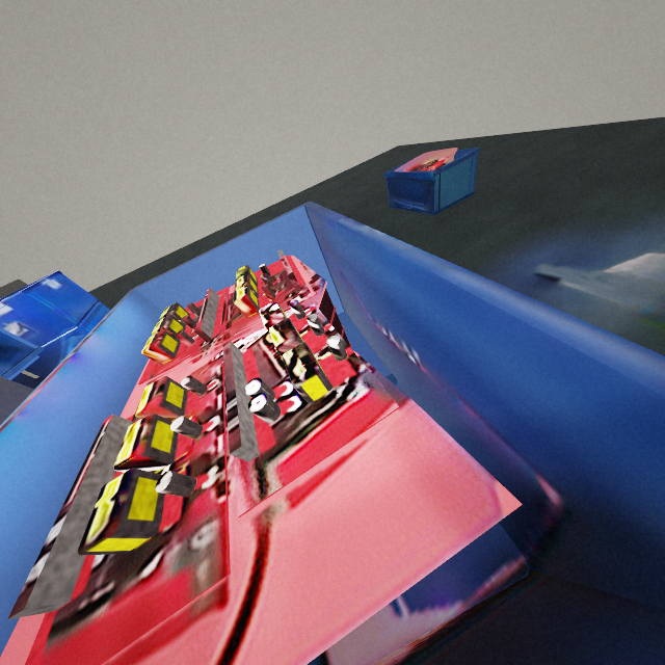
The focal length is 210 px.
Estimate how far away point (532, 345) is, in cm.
8.4
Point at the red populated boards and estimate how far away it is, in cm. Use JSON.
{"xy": [411, 506], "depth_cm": 10.8}
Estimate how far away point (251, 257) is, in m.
0.402
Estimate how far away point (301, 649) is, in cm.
8.9
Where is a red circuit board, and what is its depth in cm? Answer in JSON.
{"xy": [147, 558], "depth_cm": 13.1}
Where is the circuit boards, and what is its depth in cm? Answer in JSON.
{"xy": [427, 162], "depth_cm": 135.5}
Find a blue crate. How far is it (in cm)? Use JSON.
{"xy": [440, 188], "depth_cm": 130.7}
